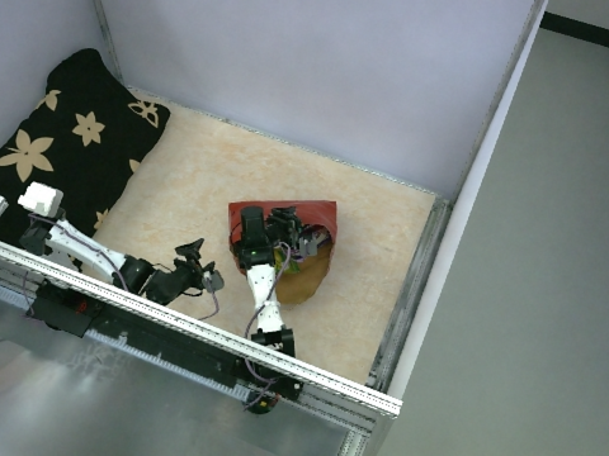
(1) what's the real distance the surface at 226,328 to the surface at 264,19
Report lengths in feet. Format: JSON
Solution: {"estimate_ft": 3}
(2) what's the real distance the surface at 220,191 to the surface at 60,256
Report lengths in feet. Format: JSON
Solution: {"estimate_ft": 2}
(3) what's the real distance the surface at 284,233 to the surface at 316,150
Report lengths in feet. Format: JSON
Solution: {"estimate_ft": 2}
(4) Range to the surface at 284,233 (feet)? Format: JSON
Solution: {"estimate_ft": 5}
